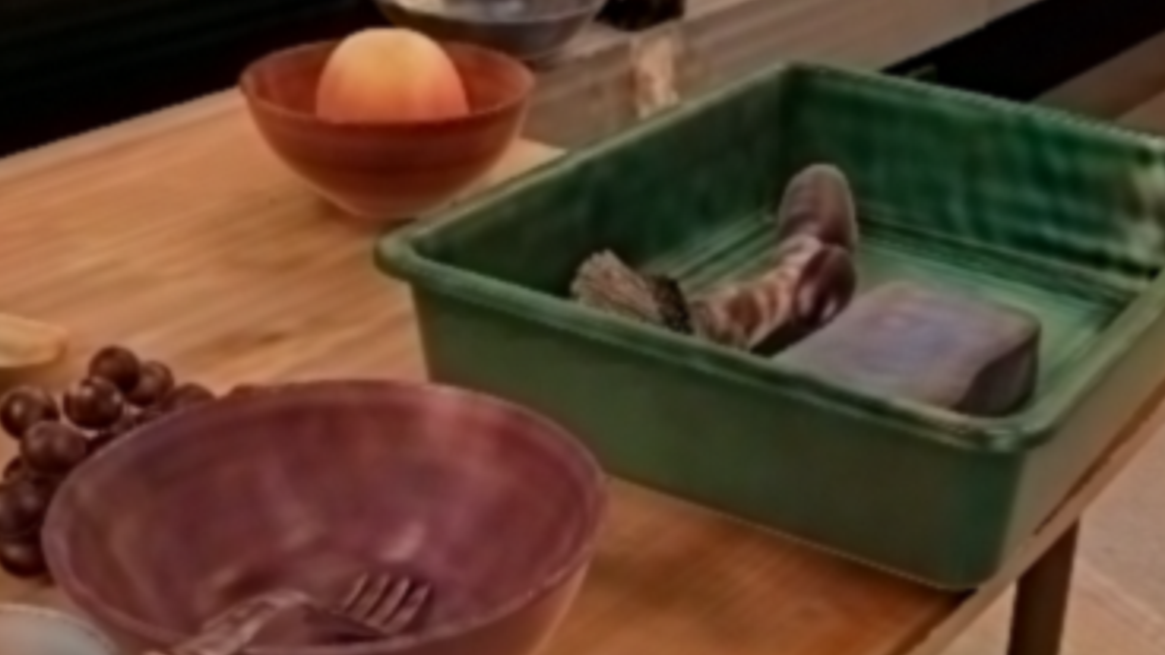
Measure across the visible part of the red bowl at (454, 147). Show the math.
Physical size: about 12.5 cm
Edges: (257, 128), (522, 128)
Size in pixels = 522 - 257 = 265 px
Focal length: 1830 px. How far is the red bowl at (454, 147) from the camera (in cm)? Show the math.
Depth = focal length * physical size / size in pixels = 1830 * 12.5 / 265 = 86.3 cm
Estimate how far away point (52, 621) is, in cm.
45.6
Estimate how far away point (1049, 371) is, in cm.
77.3
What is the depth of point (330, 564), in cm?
59.4
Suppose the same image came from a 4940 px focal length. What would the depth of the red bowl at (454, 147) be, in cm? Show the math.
Depth = focal length * physical size / size in pixels = 4940 * 12.5 / 265 = 233.0 cm
